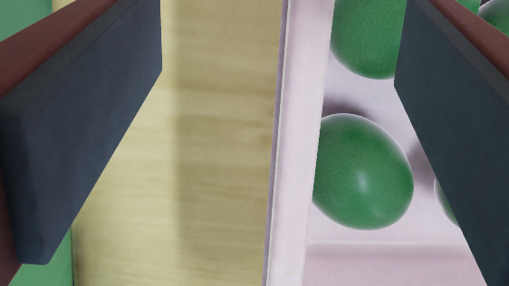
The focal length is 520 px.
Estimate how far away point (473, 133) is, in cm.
6.5
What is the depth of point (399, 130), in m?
0.309
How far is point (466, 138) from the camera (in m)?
0.067
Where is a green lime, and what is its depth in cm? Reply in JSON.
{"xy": [367, 154], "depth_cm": 25.8}
